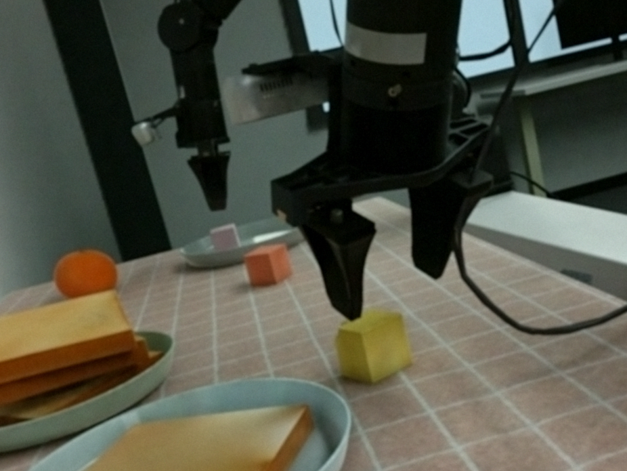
Q1. how wide would u say the orange block at (277, 261) is
A1. 4.6 cm

Q2. Say which is more distant from the camera: the orange block at (277, 261) or the yellow block at (372, 350).
A2. the orange block

